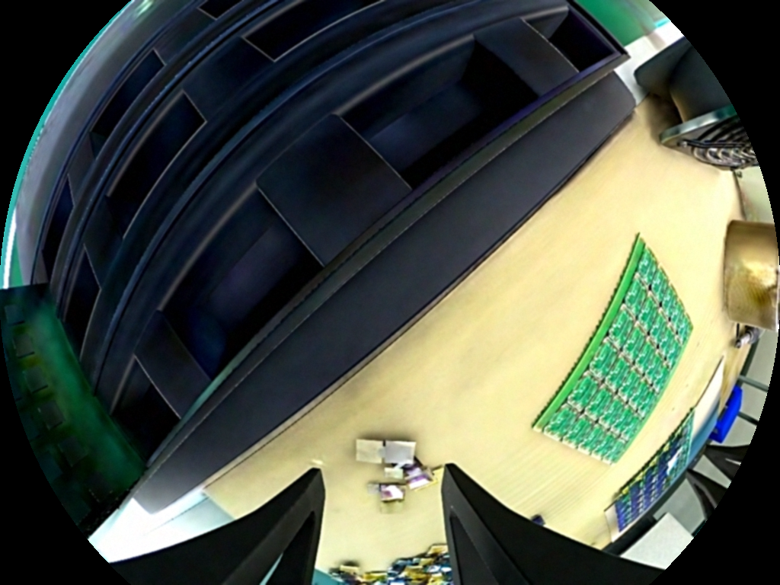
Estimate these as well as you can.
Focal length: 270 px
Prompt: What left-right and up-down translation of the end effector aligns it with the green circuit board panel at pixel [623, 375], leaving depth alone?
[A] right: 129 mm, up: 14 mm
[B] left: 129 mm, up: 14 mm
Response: [A]

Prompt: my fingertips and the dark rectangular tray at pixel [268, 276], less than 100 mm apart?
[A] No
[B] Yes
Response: [B]

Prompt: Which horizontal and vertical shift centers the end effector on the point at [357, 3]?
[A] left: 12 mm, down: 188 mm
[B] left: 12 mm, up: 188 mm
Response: [B]

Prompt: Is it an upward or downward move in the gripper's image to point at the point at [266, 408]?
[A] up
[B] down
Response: [A]

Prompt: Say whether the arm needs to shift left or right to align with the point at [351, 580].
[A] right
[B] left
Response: [B]

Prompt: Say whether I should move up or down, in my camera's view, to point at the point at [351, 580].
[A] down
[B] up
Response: [A]

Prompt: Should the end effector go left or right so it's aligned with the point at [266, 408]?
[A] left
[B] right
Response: [A]

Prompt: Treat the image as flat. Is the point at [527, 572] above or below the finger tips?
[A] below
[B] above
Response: [A]

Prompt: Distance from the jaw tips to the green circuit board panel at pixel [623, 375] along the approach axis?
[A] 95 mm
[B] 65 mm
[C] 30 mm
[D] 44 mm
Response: [C]

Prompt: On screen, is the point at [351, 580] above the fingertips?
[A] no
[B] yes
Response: [A]

